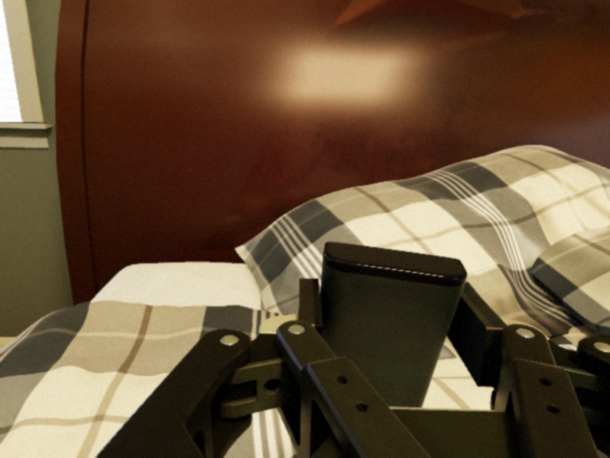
Point (607, 163) is how far from the camera? Roughly is fine.
=> 96cm.
For this image, determine the depth of point (86, 434). Roughly is fine.
=> 35cm.
Determine the additional camera distance of point (267, 207) over point (32, 398). Roughly is fine.
=> 56cm.
Depth of point (195, 241) minus depth of point (361, 403)? Roughly is fine.
=> 87cm.
Guess how far point (177, 342) is from the lens. Roughly is fine.
=> 50cm.
So how far is point (195, 241) from point (267, 207)? Roughly is fine.
=> 18cm.
